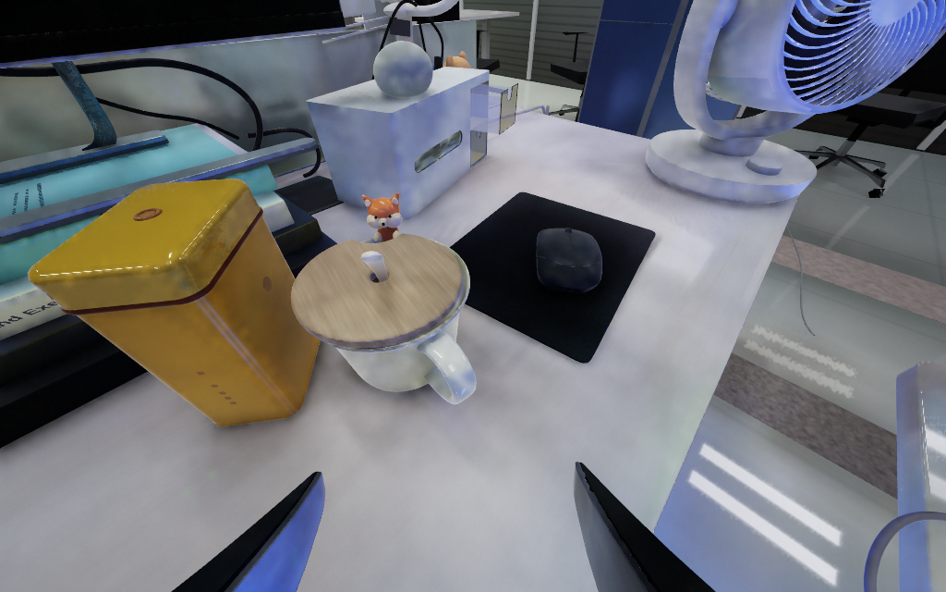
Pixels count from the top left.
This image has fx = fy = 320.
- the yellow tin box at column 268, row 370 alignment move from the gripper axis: 111 mm to the left, then 14 mm down
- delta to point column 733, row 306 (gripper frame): 242 mm to the right, then 12 mm down, then 193 mm forward
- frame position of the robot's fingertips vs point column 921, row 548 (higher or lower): higher
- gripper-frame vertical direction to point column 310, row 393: down
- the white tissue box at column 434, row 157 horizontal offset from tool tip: 40 mm to the left
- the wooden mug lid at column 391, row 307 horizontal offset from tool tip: 38 mm to the left
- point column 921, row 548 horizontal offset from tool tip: 244 mm to the right
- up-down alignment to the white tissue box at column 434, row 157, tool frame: 129 mm up
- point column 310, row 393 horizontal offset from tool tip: 108 mm to the left
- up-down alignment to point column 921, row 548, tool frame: 94 mm down
